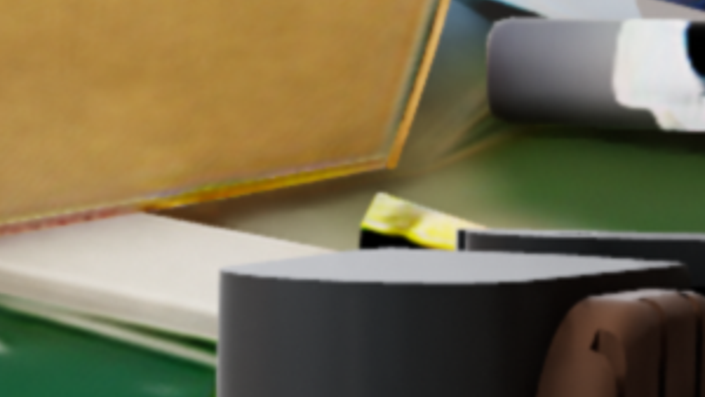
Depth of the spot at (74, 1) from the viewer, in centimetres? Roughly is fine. approx. 36 centimetres
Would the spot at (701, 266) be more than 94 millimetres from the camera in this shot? no
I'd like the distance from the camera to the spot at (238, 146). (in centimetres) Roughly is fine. approx. 40 centimetres
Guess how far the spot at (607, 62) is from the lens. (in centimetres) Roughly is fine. approx. 47 centimetres
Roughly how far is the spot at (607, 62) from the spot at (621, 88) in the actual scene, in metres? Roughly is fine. approx. 0.01 metres
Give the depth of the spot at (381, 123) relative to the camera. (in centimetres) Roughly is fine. approx. 43 centimetres
